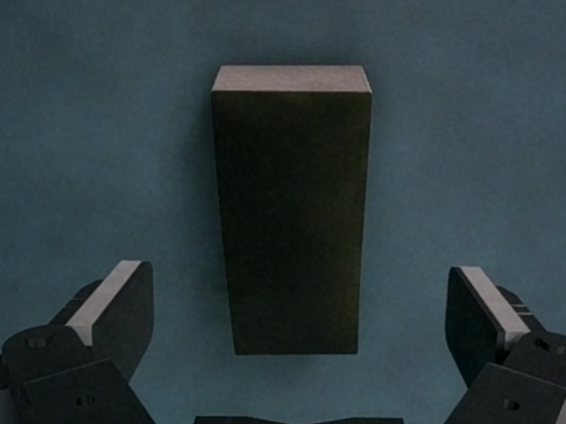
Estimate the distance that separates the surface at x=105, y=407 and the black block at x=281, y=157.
4.2 inches

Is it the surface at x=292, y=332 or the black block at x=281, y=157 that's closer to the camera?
The black block at x=281, y=157

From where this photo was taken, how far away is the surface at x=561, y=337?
4.1 inches

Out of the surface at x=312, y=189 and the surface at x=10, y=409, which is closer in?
The surface at x=10, y=409

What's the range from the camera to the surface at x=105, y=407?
3.2 inches

